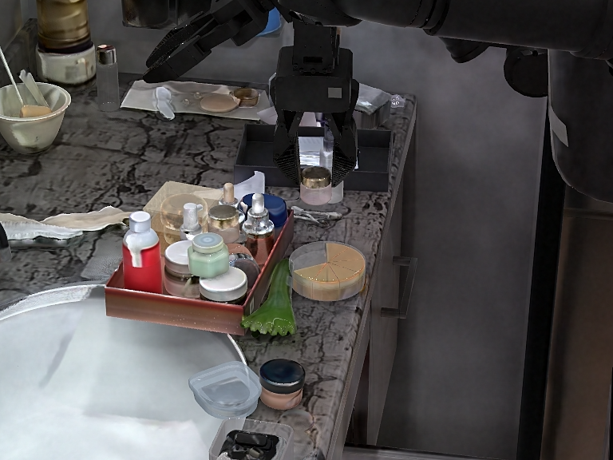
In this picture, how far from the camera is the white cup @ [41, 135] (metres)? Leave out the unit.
2.16
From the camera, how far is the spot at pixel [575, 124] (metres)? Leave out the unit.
1.69
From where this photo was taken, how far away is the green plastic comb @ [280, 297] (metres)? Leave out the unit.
1.86
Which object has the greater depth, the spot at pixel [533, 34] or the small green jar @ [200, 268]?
small green jar @ [200, 268]
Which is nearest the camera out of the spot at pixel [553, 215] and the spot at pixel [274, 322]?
spot at pixel [274, 322]
